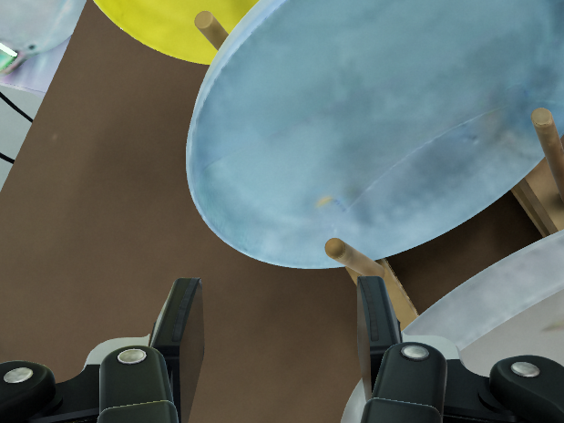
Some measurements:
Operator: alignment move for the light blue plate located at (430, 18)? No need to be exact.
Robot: right 2 inches, up 3 inches
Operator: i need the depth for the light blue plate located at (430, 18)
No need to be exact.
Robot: 10 inches
